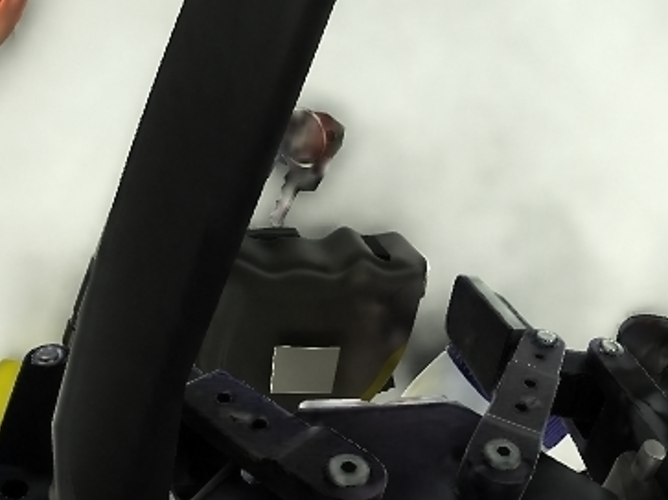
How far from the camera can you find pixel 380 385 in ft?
0.564

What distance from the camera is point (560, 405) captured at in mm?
124

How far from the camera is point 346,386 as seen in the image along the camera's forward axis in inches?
6.60

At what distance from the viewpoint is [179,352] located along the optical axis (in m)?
0.022

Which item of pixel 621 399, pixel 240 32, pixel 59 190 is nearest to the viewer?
pixel 240 32

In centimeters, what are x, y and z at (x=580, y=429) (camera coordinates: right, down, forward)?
(6.8, 4.7, 12.3)

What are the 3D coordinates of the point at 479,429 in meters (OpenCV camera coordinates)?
(0.025, 0.030, 0.081)

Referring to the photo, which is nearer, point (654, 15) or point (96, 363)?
point (96, 363)

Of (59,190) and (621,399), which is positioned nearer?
(621,399)

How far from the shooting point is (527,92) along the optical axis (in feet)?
0.578

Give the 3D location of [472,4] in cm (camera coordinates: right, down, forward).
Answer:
(5.0, -8.2, 16.1)

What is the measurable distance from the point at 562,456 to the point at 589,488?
0.694 feet

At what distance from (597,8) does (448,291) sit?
0.413 ft

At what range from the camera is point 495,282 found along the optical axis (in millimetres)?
204

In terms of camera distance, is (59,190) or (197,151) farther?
(59,190)

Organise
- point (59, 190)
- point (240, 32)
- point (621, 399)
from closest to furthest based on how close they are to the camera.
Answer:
1. point (240, 32)
2. point (621, 399)
3. point (59, 190)

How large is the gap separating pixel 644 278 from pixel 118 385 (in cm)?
25.8

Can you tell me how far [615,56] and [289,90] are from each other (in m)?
0.208

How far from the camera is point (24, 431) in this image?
2.91 inches

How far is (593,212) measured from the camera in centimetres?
20.1

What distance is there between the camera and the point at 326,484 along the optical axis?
6.7 cm

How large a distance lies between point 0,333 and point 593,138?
0.249 m

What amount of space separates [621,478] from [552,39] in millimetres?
148
